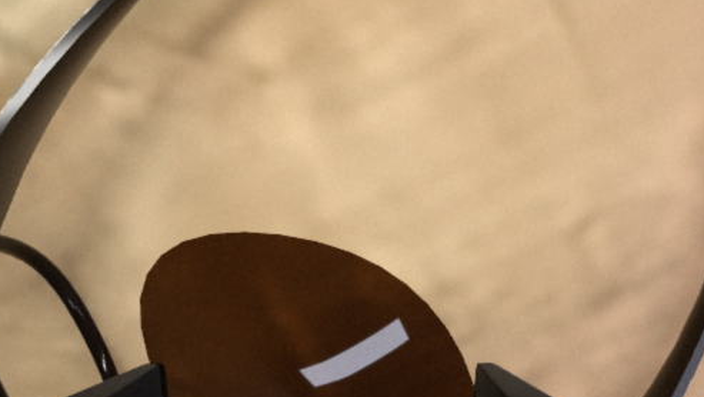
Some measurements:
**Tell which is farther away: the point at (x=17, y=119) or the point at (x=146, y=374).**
The point at (x=17, y=119)

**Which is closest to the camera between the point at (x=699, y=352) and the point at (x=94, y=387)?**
The point at (x=94, y=387)

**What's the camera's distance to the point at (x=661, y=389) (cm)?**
13.5 centimeters

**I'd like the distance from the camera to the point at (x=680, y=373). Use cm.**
13.3 centimeters

